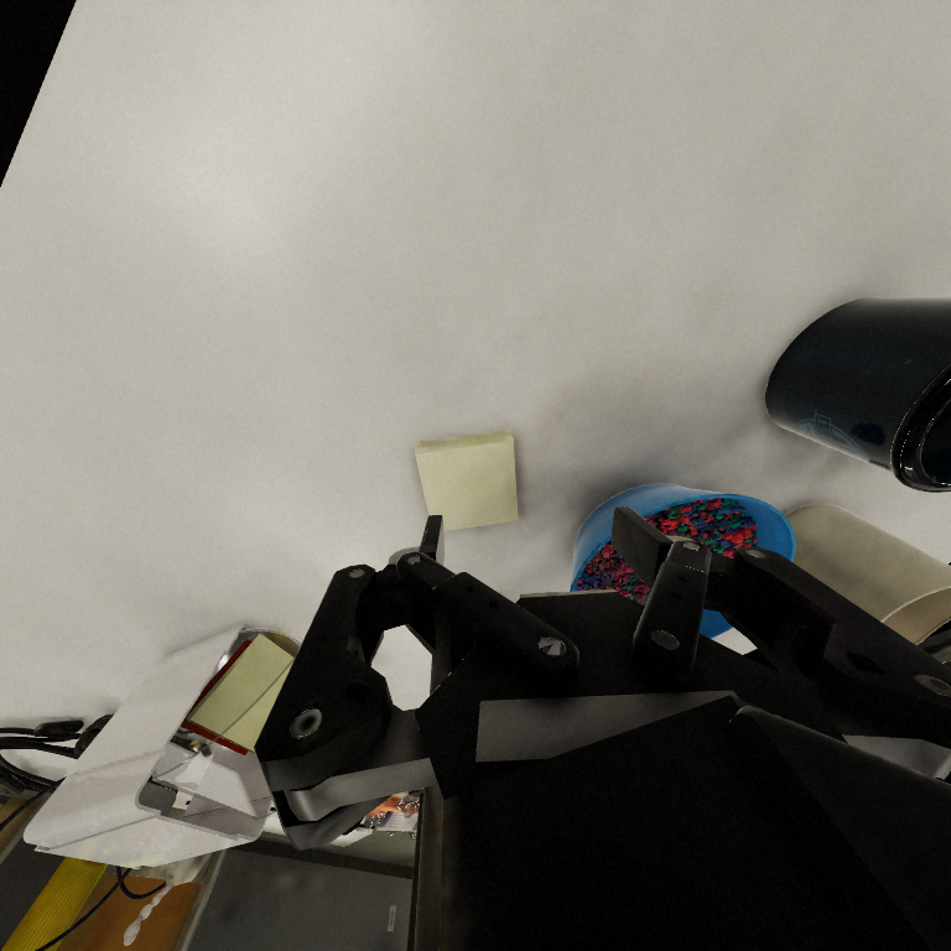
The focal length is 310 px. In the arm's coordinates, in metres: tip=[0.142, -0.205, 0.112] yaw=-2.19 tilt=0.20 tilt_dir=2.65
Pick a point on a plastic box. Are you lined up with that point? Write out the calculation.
Plastic box: at (154, 727)
Going straight down, the gripper lands at: (502, 452)
Error right in the image ~ -0.296 m
Error up in the image ~ -0.201 m
Image right, in the arm's axes = (cos(yaw), sin(yaw)) = (cos(-2.19), sin(-2.19)) = (-0.580, -0.814)
Image up, in the arm's axes = (-sin(yaw), cos(yaw)) = (0.814, -0.580)
Move = error right * image right + error up * image up = -0.296 * (-0.580, -0.814) + (-0.201) * (0.814, -0.580) = (0.008, 0.358) m
Goal = tip + move = (0.142, -0.205) + (0.008, 0.358) = (0.150, 0.153) m
Distance to move = sqrt(0.008**2 + 0.358**2) = 0.358 m
Lined up (within 0.02 m)? 0.358 >= 0.02, so no
